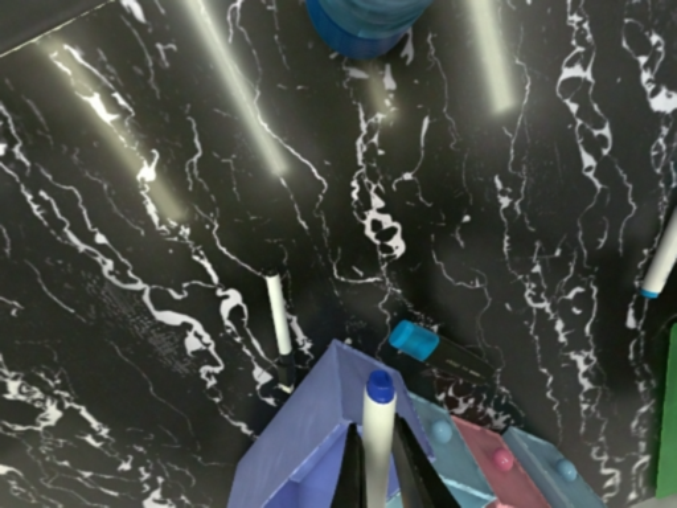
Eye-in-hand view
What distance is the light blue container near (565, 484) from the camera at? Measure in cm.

It's 25.6 cm away.

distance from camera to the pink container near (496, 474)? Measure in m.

Around 0.238 m.

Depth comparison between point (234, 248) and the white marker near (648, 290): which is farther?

Probably the white marker near (648, 290).

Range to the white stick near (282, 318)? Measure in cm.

Roughly 20.7 cm from the viewpoint.

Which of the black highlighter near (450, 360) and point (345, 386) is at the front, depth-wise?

Looks like point (345, 386).

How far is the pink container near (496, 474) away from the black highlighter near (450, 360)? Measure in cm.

About 10.9 cm apart.

